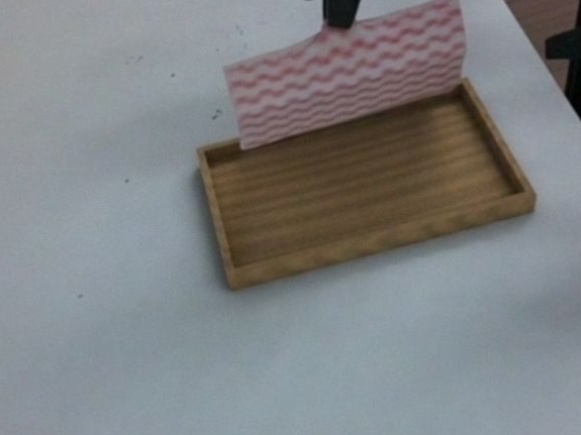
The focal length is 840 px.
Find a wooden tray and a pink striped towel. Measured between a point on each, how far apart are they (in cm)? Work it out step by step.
Wooden tray: at (475, 220), depth ≈ 85.0 cm
Pink striped towel: at (345, 61), depth ≈ 79.4 cm
Difference across the image ≈ 19.8 cm
Depth difference = 85.0 - 79.4 = 5.6 cm
Distance = √(difference across the image² + depth difference²) = √(19.8² + 5.6²) = 20.6 cm
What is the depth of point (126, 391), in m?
0.807
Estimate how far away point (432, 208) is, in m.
0.873
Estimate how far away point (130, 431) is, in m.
0.780
